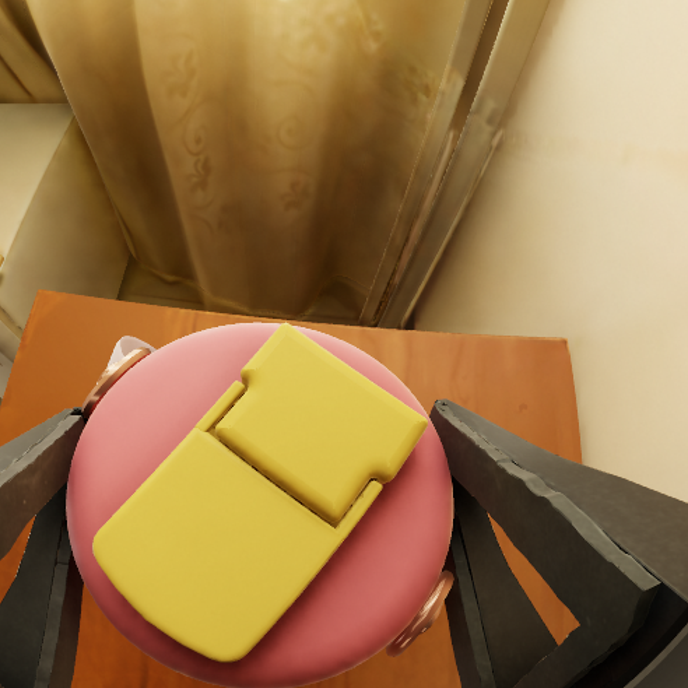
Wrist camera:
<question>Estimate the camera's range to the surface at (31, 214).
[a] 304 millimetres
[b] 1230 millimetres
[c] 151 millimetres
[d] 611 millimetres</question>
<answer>[d]</answer>
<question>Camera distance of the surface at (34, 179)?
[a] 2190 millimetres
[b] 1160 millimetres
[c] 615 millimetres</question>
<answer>[c]</answer>
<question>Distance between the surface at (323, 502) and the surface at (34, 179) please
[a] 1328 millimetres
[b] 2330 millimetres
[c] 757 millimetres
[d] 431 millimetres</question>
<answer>[c]</answer>
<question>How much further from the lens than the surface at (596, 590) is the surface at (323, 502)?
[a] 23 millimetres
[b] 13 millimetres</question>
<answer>[a]</answer>
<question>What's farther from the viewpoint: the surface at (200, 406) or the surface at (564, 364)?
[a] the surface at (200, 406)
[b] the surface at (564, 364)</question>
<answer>[b]</answer>
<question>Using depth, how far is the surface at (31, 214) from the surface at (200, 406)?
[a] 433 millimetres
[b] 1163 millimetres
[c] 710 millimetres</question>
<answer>[c]</answer>
